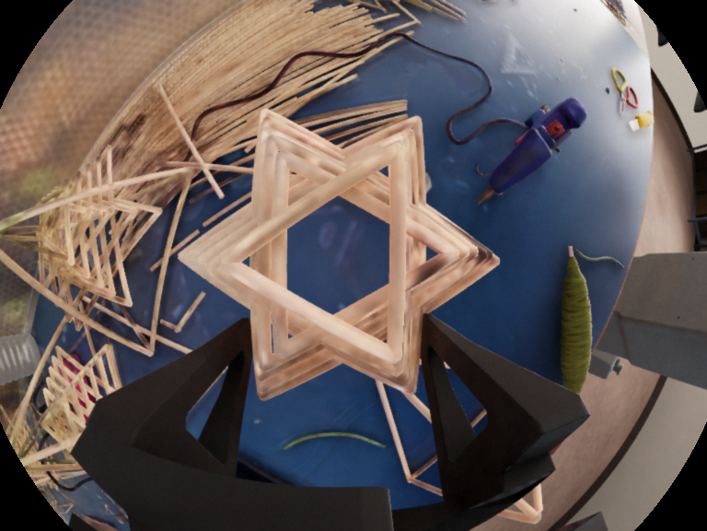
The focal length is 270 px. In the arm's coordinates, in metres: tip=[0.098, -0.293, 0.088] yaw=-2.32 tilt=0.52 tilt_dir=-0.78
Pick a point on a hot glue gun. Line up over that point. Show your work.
Hot glue gun: at (548, 138)
Where the gripper would land: (334, 300)
Gap right in the picture ≈ 0.152 m
Gap up in the picture ≈ 0.122 m
Picture right, in the arm's axes = (cos(yaw), sin(yaw)) = (cos(-2.32), sin(-2.32)) = (-0.681, -0.732)
Picture up, in the arm's axes = (-sin(yaw), cos(yaw)) = (0.732, -0.681)
Move = gap right · picture right + gap up · picture up = 0.152 · (-0.681, -0.732) + 0.122 · (0.732, -0.681) = (-0.014, -0.194) m
Target = tip + move = (0.098, -0.293) + (-0.014, -0.194) = (0.084, -0.487) m
Distance to move = √((-0.014)² + (-0.194)²) = 0.195 m
Already lined up (within 0.02 m)? 0.195 ≥ 0.02, so no
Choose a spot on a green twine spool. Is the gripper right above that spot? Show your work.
Green twine spool: at (577, 329)
Where the gripper would land: (334, 300)
Gap right in the picture ≈ 0.230 m
Gap up in the picture ≈ -0.033 m
Picture right, in the arm's axes = (cos(yaw), sin(yaw)) = (cos(-2.32), sin(-2.32)) = (-0.681, -0.732)
Picture up, in the arm's axes = (-sin(yaw), cos(yaw)) = (0.732, -0.681)
Move = gap right · picture right + gap up · picture up = 0.230 · (-0.681, -0.732) + (-0.033) · (0.732, -0.681) = (-0.181, -0.146) m
Target = tip + move = (0.098, -0.293) + (-0.181, -0.146) = (-0.083, -0.439) m
Distance to move = √((-0.181)² + (-0.146)²) = 0.233 m
Lined up (within 0.02 m)? 0.233 ≥ 0.02, so no
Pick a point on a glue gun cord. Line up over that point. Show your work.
Glue gun cord: at (240, 100)
Where the gripper would land: (334, 300)
Gap right in the picture ≈ -0.083 m
Gap up in the picture ≈ 0.164 m
Picture right, in the arm's axes = (cos(yaw), sin(yaw)) = (cos(-2.32), sin(-2.32)) = (-0.681, -0.732)
Picture up, in the arm's axes = (-sin(yaw), cos(yaw)) = (0.732, -0.681)
Move = gap right · picture right + gap up · picture up = -0.083 · (-0.681, -0.732) + 0.164 · (0.732, -0.681) = (0.177, -0.051) m
Target = tip + move = (0.098, -0.293) + (0.177, -0.051) = (0.275, -0.344) m
Distance to move = √(0.177² + (-0.051)²) = 0.184 m
Already lined up (within 0.02 m)? 0.184 ≥ 0.02, so no
